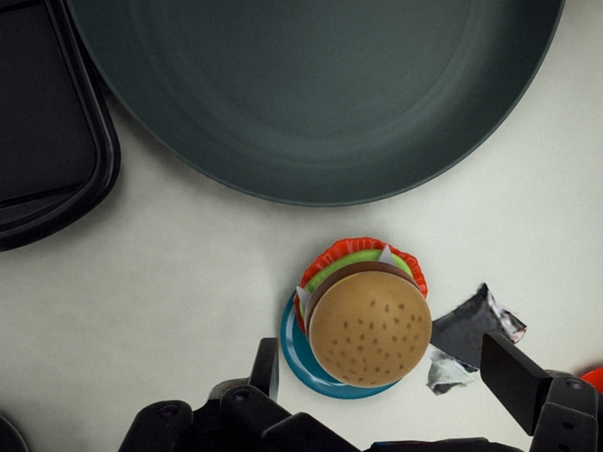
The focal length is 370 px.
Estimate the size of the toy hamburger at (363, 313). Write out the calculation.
Physical span: about 8.0 cm
Opposite edges: (349, 237), (377, 387)
Span in the image = sqrt((377 - 349)^2 + (387 - 237)^2) = 153 px
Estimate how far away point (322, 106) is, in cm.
22.0
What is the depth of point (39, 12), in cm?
20.5
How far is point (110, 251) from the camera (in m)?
0.235
